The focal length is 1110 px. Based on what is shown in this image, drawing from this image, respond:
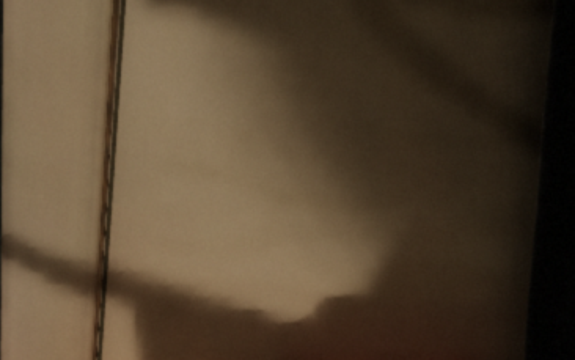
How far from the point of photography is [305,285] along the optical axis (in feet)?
0.70

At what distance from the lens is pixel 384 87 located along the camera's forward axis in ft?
0.64

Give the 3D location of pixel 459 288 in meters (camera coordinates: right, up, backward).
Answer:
(0.033, -0.021, -0.214)

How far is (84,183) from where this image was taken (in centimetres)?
20.2

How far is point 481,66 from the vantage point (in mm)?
193

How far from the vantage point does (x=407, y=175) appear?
203 mm

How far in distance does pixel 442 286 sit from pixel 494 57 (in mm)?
48

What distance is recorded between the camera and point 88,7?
186mm

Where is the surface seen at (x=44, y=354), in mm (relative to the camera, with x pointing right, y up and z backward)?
(-48, -35, -220)

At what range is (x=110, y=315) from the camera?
218mm

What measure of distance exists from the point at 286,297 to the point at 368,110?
0.140ft

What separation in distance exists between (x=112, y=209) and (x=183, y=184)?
1.5cm

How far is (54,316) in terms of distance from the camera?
0.709ft

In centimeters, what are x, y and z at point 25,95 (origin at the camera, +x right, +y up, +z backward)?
(-4.6, 1.5, -19.4)

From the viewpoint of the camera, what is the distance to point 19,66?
19.2 centimetres
